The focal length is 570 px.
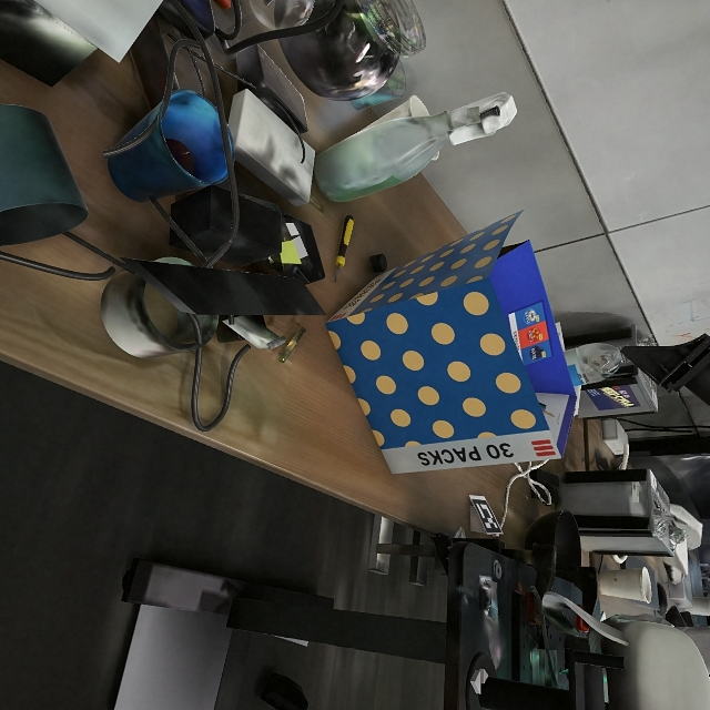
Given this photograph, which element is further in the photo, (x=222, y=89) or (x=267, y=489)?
(x=267, y=489)

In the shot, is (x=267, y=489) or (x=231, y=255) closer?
(x=231, y=255)

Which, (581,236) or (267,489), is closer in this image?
(581,236)

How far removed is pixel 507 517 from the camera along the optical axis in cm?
109.4

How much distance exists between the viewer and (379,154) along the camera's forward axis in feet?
2.28

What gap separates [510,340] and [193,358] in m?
0.33

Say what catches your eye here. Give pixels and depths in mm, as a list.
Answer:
- long black slab (196,292): 447 mm
- white cup (636,577): 1436 mm

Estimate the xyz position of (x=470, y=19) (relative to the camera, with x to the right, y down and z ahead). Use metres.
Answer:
(0.164, -0.475, 0.804)

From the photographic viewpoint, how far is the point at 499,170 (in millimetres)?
1046

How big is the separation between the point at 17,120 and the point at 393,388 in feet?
1.58

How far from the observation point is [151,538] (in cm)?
114.0

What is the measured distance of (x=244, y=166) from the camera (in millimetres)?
644

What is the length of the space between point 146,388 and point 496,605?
1.671 ft

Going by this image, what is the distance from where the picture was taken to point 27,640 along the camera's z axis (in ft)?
3.05

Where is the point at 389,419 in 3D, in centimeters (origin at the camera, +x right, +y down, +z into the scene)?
(4.6, 8.5, 74.6)

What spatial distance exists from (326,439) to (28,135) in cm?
43.9

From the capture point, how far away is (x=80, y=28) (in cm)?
41.5

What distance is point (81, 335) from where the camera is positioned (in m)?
0.46
